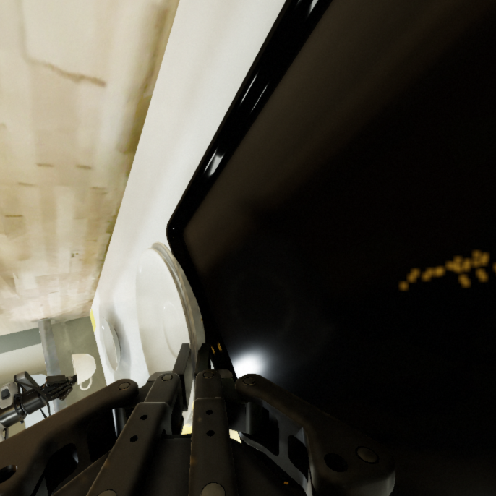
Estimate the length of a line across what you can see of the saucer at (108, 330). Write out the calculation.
Actual size ≈ 14.3 cm
Edge pixels: (105, 318), (117, 367)
Apparent size = √((117 - 105)² + (367 - 318)²) = 50 px
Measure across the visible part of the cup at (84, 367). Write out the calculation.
Actual size ≈ 12.5 cm
Edge pixels: (82, 353), (88, 387)
Apparent size = √((88 - 82)² + (387 - 353)²) = 35 px
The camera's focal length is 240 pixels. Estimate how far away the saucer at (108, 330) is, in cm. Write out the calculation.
Depth = focal length × actual size / apparent size = 240 × 14.3 / 50 = 68.6 cm
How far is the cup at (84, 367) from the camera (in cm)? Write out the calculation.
Depth = focal length × actual size / apparent size = 240 × 12.5 / 35 = 85.7 cm
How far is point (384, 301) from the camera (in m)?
0.131
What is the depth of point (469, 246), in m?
0.102
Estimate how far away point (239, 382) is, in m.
0.106
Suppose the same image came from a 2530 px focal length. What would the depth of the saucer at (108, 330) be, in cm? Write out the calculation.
Depth = focal length × actual size / apparent size = 2530 × 14.3 / 50 = 723.6 cm
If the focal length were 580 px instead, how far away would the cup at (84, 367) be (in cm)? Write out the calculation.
Depth = focal length × actual size / apparent size = 580 × 12.5 / 35 = 207.1 cm
